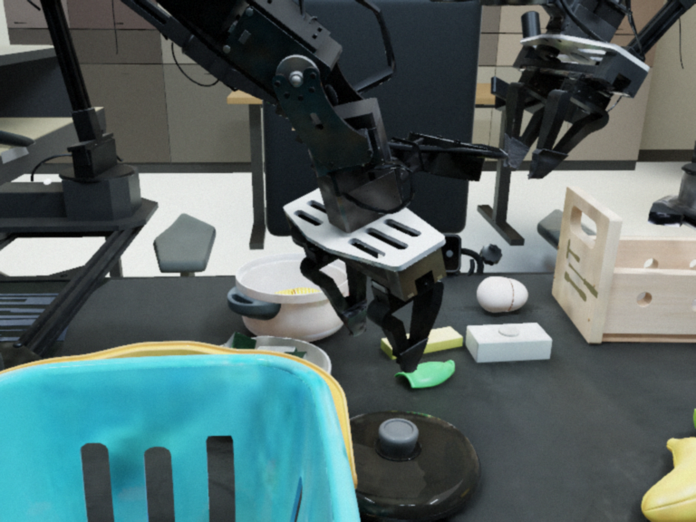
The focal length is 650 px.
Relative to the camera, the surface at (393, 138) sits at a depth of 46.7cm.
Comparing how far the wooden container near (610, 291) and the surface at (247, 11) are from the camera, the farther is the wooden container near (610, 291).
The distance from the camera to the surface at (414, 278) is 40.3cm.
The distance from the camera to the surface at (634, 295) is 61.6cm.
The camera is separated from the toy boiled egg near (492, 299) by 67.9cm.
